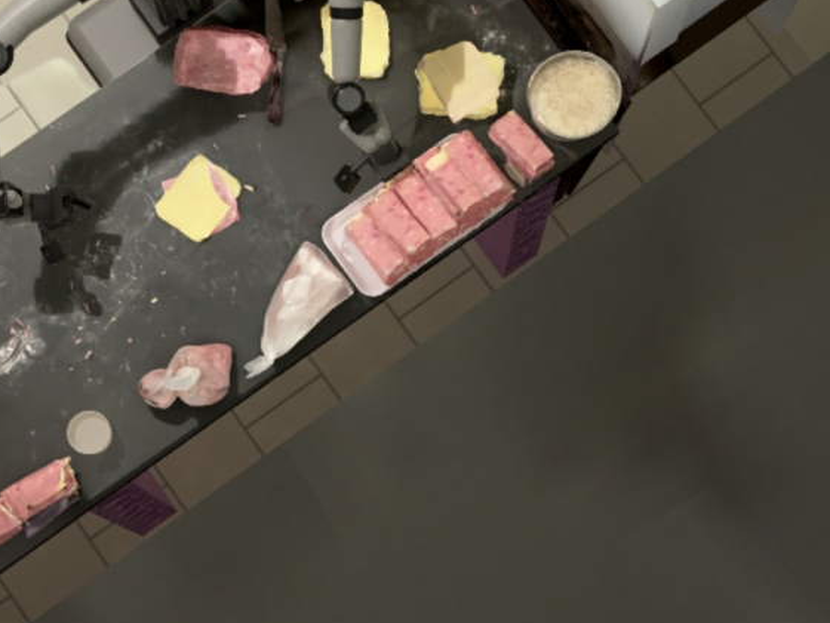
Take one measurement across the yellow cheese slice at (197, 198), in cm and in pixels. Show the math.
True span ≈ 15.0 cm
Edges: (176, 228), (222, 167)
Span in pixels = √((222 − 176)² + (228 − 167)²) = 76 px
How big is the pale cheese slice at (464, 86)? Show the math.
True span ≈ 13.5 cm
Edges: (443, 50), (478, 108)
Span in pixels = √((478 − 443)² + (108 − 50)²) = 68 px
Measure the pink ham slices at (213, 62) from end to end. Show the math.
True span ≈ 15.9 cm
Edges: (183, 60), (263, 67)
Span in pixels = √((263 − 183)² + (67 − 60)²) = 80 px
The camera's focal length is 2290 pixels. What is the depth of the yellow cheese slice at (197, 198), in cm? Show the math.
Depth = focal length × true span / span in pixels = 2290 × 15.0 / 76 = 452.0 cm
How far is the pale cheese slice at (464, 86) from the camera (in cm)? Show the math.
Depth = focal length × true span / span in pixels = 2290 × 13.5 / 68 = 454.6 cm
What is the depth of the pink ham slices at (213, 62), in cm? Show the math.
Depth = focal length × true span / span in pixels = 2290 × 15.9 / 80 = 455.1 cm
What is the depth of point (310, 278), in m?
4.430
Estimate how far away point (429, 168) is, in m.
4.383
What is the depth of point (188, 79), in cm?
450.4
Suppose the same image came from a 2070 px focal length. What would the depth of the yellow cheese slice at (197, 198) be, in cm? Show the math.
Depth = focal length × true span / span in pixels = 2070 × 15.0 / 76 = 408.6 cm
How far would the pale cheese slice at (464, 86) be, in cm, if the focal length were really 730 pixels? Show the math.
Depth = focal length × true span / span in pixels = 730 × 13.5 / 68 = 144.9 cm
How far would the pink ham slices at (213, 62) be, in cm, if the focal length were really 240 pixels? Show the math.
Depth = focal length × true span / span in pixels = 240 × 15.9 / 80 = 47.7 cm
